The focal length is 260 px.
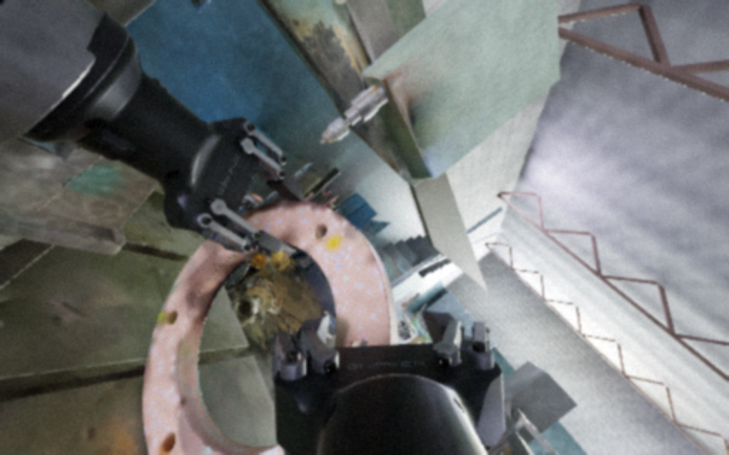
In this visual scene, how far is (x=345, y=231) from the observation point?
9.42 inches

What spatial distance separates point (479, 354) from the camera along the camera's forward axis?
10.6 centimetres

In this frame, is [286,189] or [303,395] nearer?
[303,395]

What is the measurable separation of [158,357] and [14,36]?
279mm

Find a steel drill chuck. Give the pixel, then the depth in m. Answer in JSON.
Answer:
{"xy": [332, 135], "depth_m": 0.861}

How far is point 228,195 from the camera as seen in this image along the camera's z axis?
0.19 m

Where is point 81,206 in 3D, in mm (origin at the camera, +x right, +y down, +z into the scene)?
(-276, -20, 258)

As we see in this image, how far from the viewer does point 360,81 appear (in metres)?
0.93

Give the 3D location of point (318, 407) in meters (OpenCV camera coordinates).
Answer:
(-0.016, 0.062, 0.091)

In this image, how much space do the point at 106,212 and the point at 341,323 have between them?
0.902ft

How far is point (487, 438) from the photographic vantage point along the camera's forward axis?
0.311 ft

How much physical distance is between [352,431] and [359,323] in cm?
13.9

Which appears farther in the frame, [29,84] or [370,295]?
[370,295]

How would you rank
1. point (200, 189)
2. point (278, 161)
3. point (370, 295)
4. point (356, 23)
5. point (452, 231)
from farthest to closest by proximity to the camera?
1. point (452, 231)
2. point (356, 23)
3. point (278, 161)
4. point (370, 295)
5. point (200, 189)

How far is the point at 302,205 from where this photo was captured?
0.27 meters

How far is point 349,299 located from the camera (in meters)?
0.21

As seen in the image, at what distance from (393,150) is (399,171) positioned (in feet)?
0.39

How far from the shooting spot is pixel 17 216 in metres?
0.22
